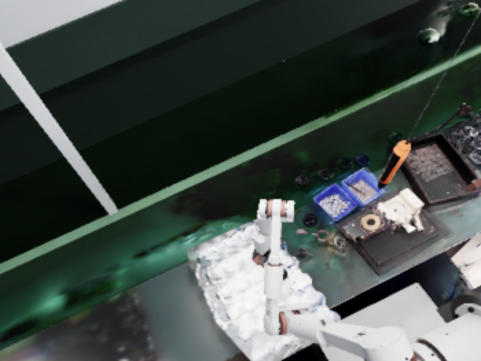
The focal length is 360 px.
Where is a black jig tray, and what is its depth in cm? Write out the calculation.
Location: (392, 229)
Endpoints: (357, 251), (424, 209)
Size in pixels = √((424 − 357)² + (251 − 209)²) = 79 px
Physical size ≈ 33.5 cm
Depth = focal length × physical size / size in pixels = 360 × 33.5 / 79 = 152.7 cm
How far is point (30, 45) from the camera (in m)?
1.878
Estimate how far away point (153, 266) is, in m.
1.512
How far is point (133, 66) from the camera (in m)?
2.105
